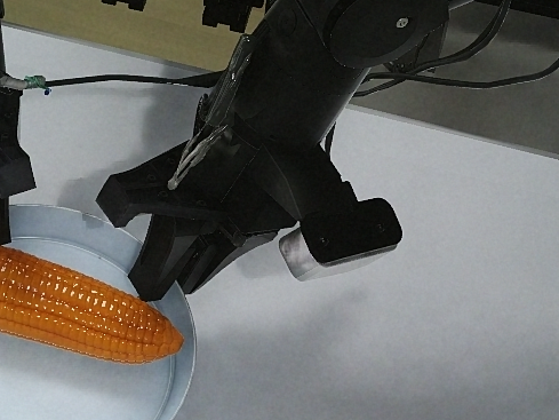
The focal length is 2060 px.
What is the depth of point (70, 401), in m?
1.12
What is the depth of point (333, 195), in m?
1.06
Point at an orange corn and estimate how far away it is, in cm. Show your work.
Position in the image: (89, 315)
Edge pixels: (52, 346), (72, 270)
Size in pixels = √((72 − 52)² + (346 − 270)²) = 79 px
Physical size ≈ 4.3 cm
Distance = focal length × physical size ÷ size in pixels = 2060 × 4.3 ÷ 79 = 112.1 cm
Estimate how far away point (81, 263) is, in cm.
117.5
